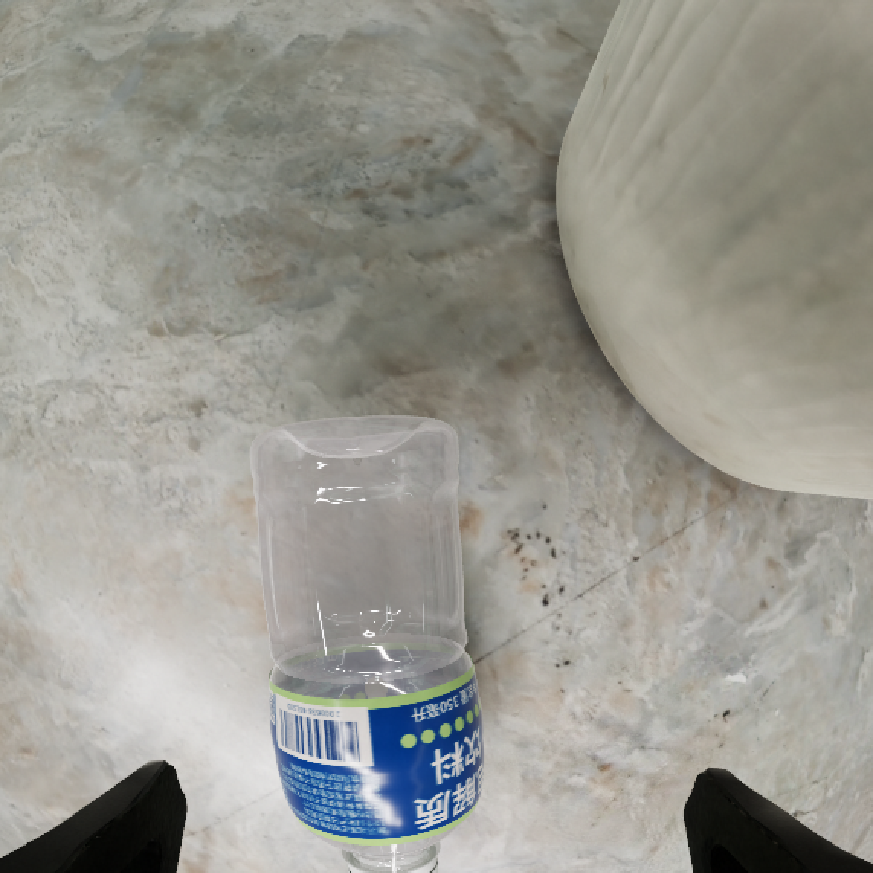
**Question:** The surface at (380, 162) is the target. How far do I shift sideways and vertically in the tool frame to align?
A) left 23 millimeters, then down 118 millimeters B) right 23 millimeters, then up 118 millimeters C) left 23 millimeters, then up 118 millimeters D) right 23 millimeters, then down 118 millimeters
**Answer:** C)

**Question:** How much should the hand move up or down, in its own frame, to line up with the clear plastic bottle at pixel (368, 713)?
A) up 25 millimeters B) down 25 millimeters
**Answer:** B)

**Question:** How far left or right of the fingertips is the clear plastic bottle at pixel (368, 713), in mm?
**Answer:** left 17 millimeters

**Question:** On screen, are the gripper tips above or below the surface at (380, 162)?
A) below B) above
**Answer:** A)

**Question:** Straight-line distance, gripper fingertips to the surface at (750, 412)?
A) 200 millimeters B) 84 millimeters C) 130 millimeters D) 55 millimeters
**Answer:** C)

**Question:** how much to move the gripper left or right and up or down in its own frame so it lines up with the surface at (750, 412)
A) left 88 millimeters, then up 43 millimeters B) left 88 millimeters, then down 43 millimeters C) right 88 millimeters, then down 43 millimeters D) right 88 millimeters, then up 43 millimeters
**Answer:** D)

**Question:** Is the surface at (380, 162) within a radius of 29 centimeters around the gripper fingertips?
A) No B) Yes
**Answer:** B)

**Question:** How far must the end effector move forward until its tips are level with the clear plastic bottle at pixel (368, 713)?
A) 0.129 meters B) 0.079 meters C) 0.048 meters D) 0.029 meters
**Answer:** C)

